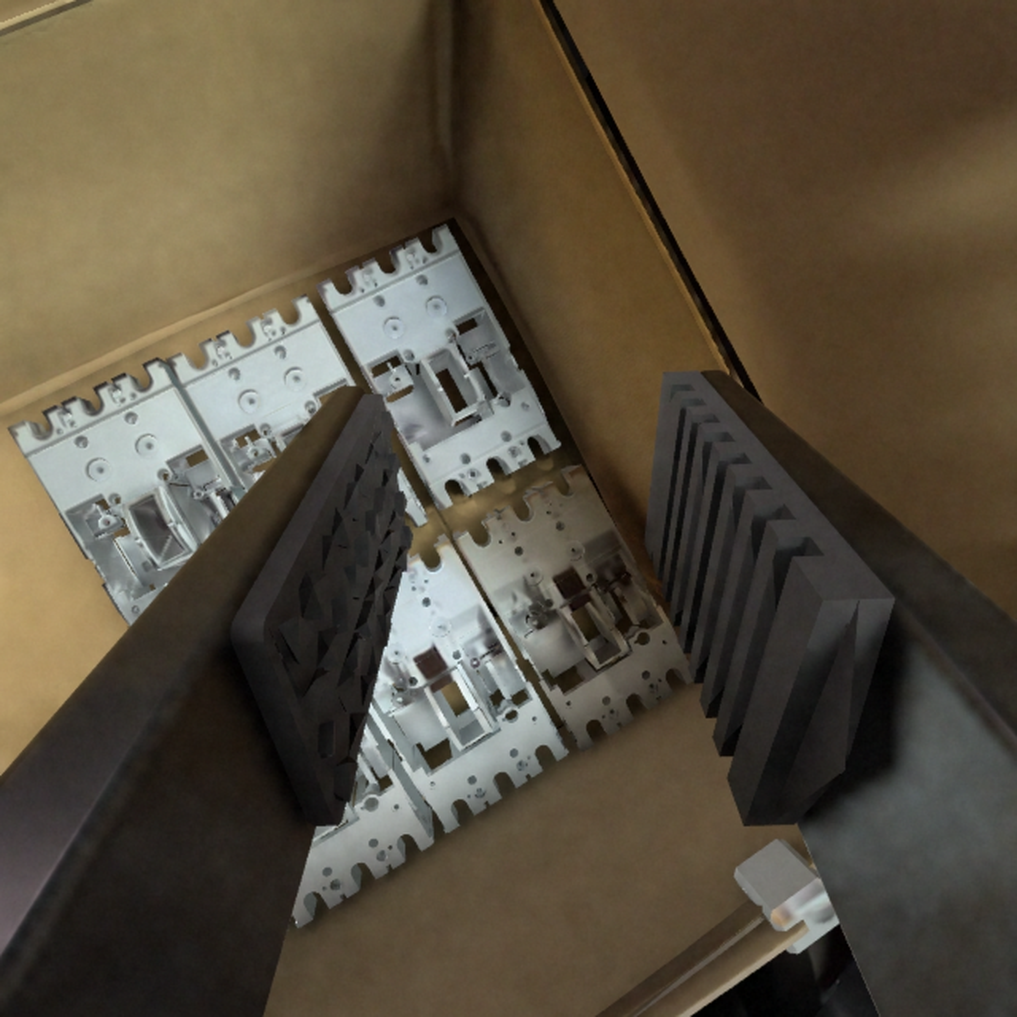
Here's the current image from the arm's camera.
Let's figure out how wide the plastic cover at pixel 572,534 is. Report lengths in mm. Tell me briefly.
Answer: To fit around the plastic cover at pixel 572,534, the fingers should spread 75 millimetres.
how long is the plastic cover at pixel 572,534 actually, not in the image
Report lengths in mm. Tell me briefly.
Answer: The estimated length of the plastic cover at pixel 572,534 is 108 millimetres.
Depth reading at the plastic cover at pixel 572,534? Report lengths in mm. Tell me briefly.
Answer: The range from the camera to the plastic cover at pixel 572,534 is 284 millimetres.
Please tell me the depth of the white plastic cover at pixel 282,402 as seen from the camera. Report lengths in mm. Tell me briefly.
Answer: The distance from the camera to the white plastic cover at pixel 282,402 is 279 millimetres.
